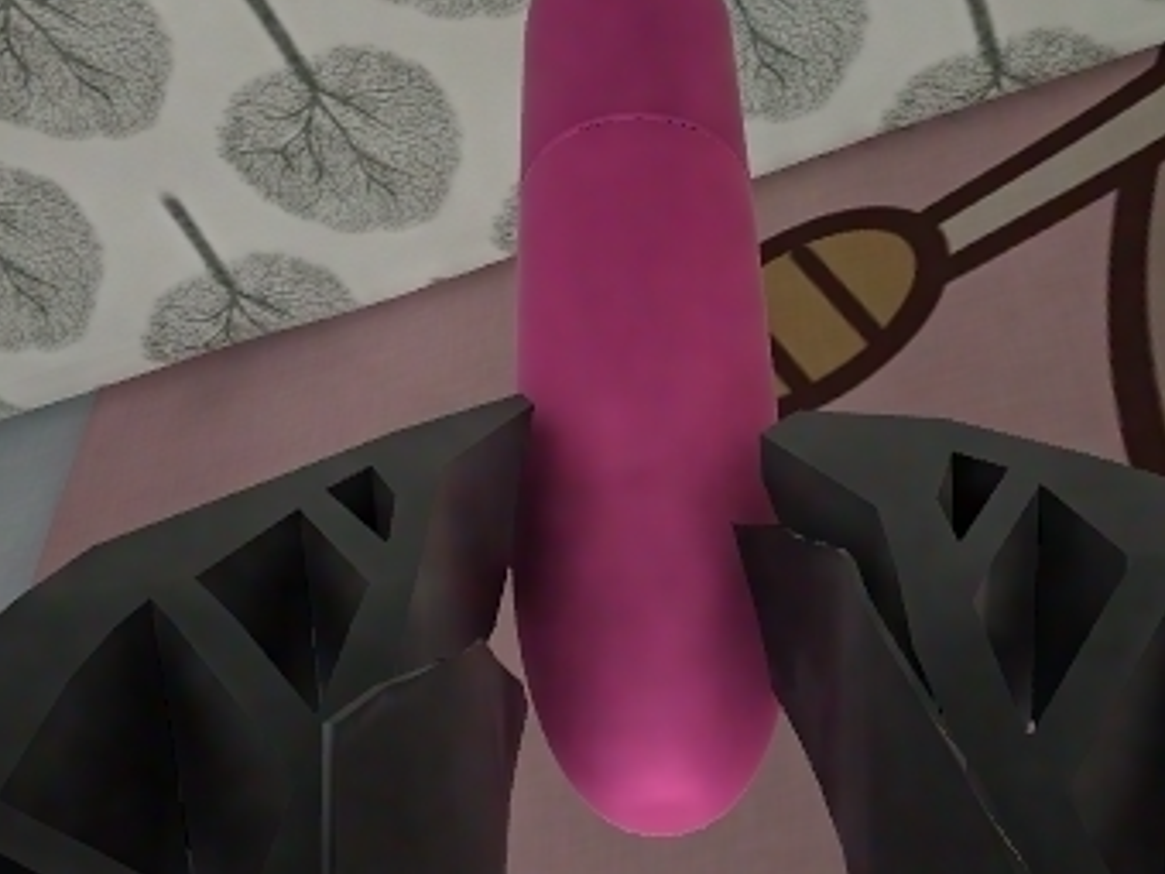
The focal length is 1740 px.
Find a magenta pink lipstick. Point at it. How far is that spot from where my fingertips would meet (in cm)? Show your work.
Where the fingertips would meet: at (650, 517), depth ~ 12.2 cm
Magenta pink lipstick: at (601, 18), depth ~ 14.4 cm
Forward = object depth - fingertip depth = 14.4 - 12.2 = 2.2 cm
Right of the fingertips ~ -0.3 cm
Down from the fingertips ~ -3.7 cm
Total distance = sqrt(forward**2 + right**2 + down**2) = sqrt(2.2**2 + (-0.3)**2 + (-3.7)**2) = 4.3 cm
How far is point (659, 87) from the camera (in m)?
0.138
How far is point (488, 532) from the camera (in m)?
0.113
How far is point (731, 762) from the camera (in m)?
0.104
